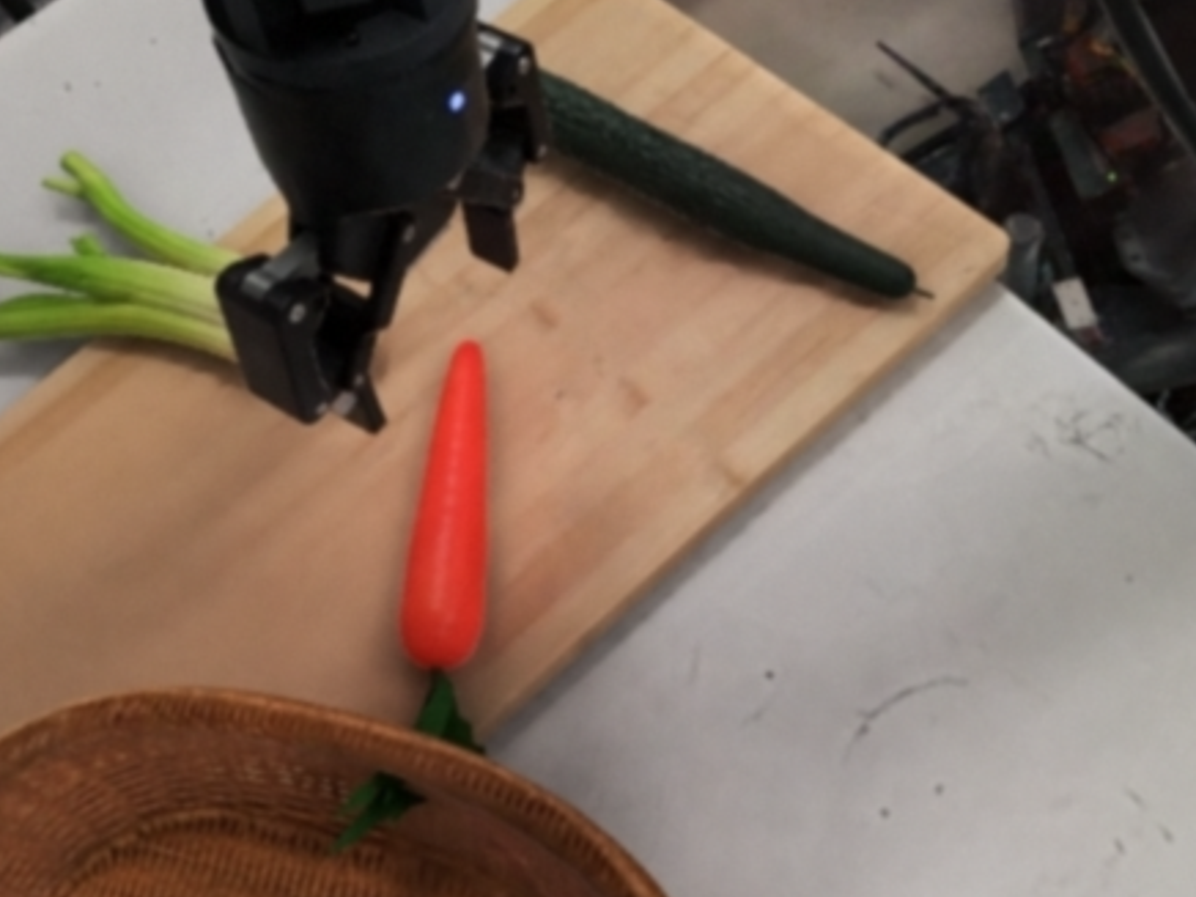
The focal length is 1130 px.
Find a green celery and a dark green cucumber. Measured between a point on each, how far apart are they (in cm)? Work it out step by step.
Green celery: at (193, 275), depth ≈ 65.0 cm
Dark green cucumber: at (711, 204), depth ≈ 58.6 cm
Difference in the image plane ≈ 29.4 cm
Depth difference = 65.0 - 58.6 = 6.4 cm
Straight-line distance = sqrt(difference in the image plane^2 + depth difference^2) = sqrt(29.4^2 + 6.4^2) = 30.1 cm
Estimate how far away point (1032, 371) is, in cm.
56.3
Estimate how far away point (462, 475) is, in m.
0.555
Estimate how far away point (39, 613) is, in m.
0.610
